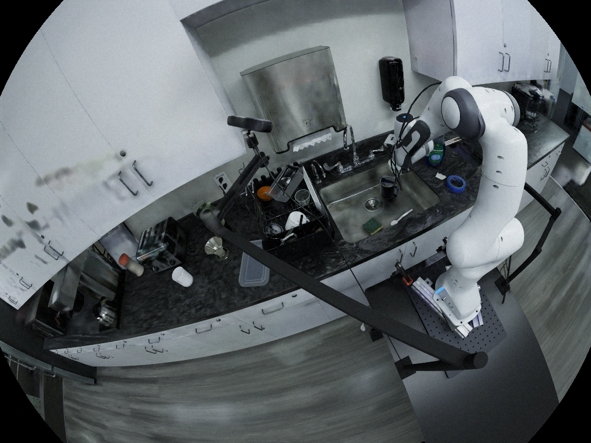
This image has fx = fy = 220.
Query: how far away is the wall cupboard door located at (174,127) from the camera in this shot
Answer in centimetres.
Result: About 56.8 centimeters.
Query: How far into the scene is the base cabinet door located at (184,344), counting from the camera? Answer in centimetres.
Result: Roughly 116.9 centimeters from the viewpoint.
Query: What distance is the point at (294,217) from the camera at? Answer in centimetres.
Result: Roughly 86.9 centimeters.
